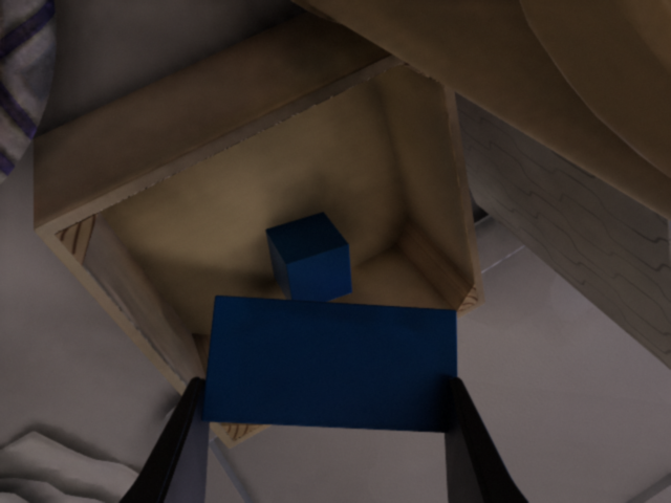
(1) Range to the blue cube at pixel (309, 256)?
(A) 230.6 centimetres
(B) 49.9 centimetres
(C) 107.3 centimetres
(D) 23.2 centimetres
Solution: D
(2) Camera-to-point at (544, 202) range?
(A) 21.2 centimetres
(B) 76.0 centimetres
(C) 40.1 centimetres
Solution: A
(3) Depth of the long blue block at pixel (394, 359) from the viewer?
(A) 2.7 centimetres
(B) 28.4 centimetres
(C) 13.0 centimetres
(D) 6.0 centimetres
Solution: C
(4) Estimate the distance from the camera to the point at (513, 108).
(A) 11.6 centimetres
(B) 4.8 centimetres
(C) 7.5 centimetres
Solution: C
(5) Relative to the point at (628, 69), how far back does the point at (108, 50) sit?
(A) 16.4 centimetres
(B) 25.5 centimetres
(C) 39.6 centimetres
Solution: A
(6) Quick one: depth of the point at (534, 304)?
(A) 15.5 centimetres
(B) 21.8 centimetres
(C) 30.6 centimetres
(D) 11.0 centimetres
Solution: C
